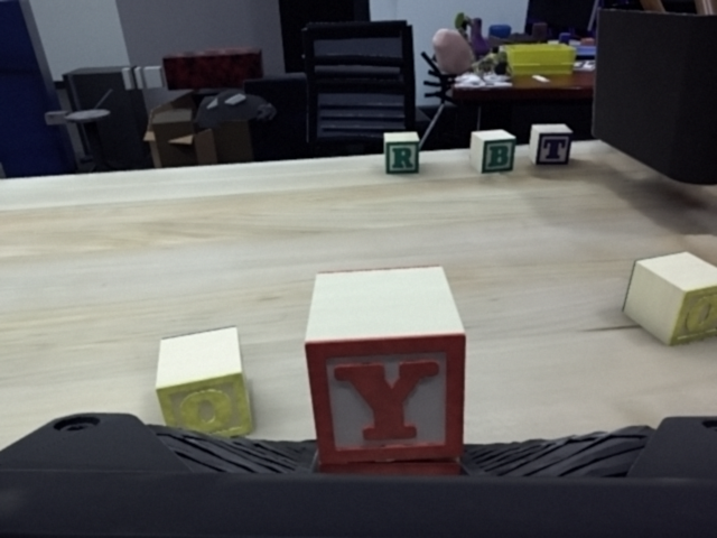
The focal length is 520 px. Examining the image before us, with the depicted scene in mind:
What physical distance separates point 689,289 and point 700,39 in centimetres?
15.3

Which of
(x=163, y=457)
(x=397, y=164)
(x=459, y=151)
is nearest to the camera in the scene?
(x=163, y=457)

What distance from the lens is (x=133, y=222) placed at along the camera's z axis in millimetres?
381

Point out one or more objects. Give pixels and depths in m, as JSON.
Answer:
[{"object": "letter block", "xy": [493, 144], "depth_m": 0.441}]

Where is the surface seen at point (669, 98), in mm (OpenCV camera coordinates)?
(188, -104, 313)

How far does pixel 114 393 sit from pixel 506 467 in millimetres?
177

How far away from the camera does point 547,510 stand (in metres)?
0.029

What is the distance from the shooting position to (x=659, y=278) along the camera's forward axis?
0.231 meters

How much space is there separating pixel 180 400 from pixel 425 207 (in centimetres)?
25.3

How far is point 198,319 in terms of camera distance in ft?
0.868

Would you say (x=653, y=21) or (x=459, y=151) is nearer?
(x=653, y=21)

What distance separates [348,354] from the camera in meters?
0.094

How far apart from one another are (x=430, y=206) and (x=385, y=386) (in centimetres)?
30.5

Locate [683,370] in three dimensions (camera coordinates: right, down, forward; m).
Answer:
(0.138, 0.043, 0.219)

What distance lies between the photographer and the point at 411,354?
9.4 cm

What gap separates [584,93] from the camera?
1340mm

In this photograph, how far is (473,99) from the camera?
137.7 cm

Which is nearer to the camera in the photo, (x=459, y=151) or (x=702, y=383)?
(x=702, y=383)
